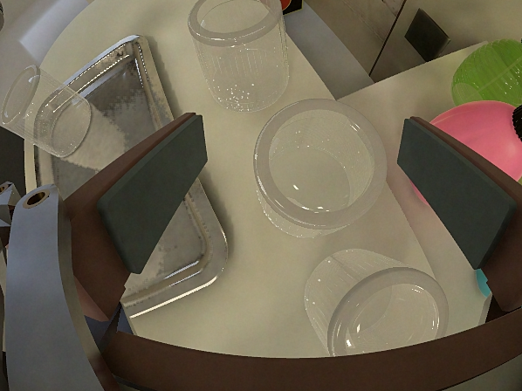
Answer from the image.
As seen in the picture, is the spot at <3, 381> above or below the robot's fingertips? In the picture, the spot at <3, 381> is below the robot's fingertips.
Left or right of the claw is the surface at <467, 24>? Right, I think.
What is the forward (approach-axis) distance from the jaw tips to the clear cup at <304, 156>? Something like 0.5 in.
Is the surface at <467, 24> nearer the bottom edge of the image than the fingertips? No.
